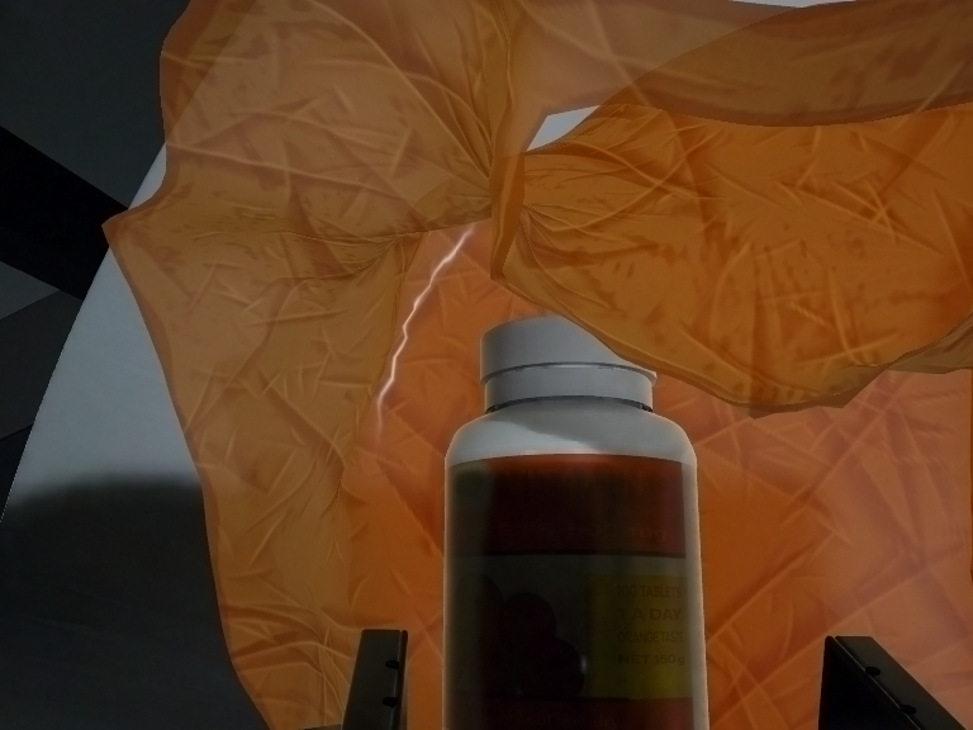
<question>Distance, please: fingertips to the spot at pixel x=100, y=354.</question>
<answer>20.1 cm</answer>
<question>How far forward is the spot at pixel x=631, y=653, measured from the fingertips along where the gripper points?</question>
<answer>2.0 cm</answer>
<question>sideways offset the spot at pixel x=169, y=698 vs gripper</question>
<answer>10.0 cm to the left</answer>
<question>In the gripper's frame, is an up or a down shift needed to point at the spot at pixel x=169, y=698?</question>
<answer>down</answer>
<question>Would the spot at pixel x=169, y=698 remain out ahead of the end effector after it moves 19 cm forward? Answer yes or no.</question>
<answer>no</answer>
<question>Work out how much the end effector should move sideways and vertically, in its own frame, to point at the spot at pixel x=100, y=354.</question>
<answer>13.1 cm to the left, then 3.2 cm up</answer>
